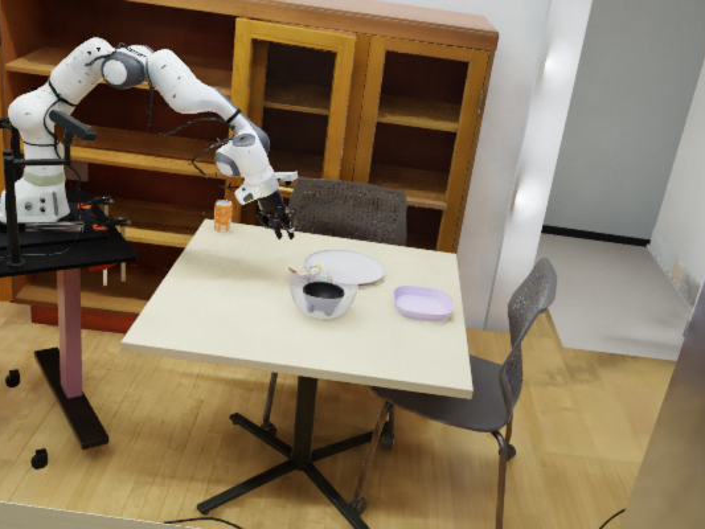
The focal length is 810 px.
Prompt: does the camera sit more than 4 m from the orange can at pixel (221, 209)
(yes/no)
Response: No.

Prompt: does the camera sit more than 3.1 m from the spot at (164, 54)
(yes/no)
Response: No.

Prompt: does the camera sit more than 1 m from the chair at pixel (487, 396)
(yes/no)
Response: Yes.

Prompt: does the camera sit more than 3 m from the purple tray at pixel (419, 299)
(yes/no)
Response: No.

